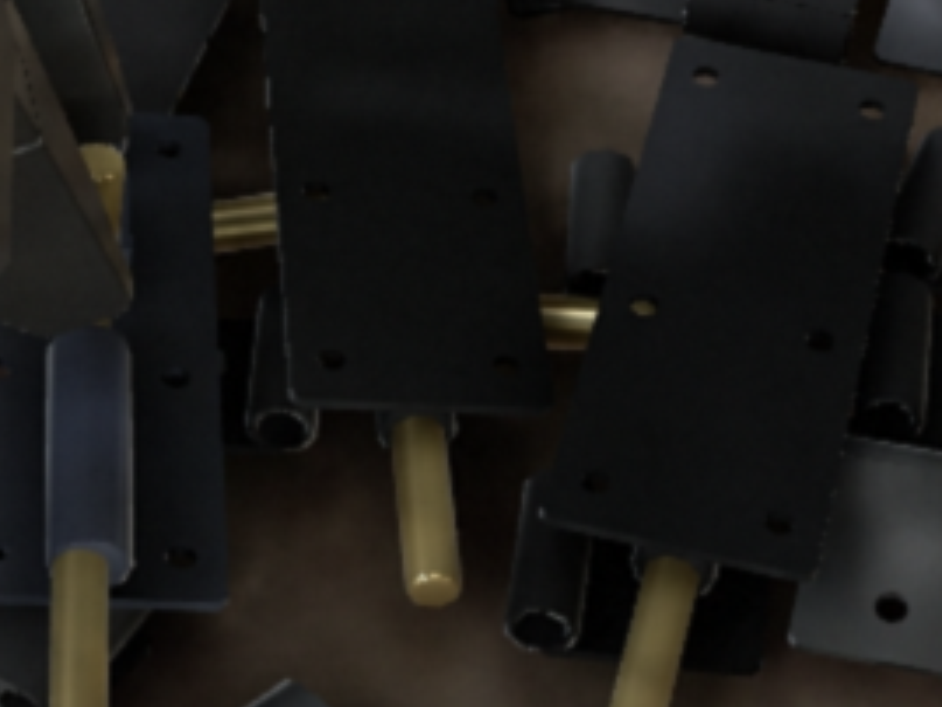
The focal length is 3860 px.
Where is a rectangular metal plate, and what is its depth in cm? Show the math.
Pixel: (761, 239)
Edge pixels: (578, 378), (846, 435)
Size in the image = √((846 − 578)² + (435 − 378)²) = 274 px
Real size ≈ 2.8 cm
Depth = focal length × real size / size in the image = 3860 × 2.8 / 274 = 39.4 cm
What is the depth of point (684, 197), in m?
0.424
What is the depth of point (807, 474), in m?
0.394
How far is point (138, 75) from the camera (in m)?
0.453
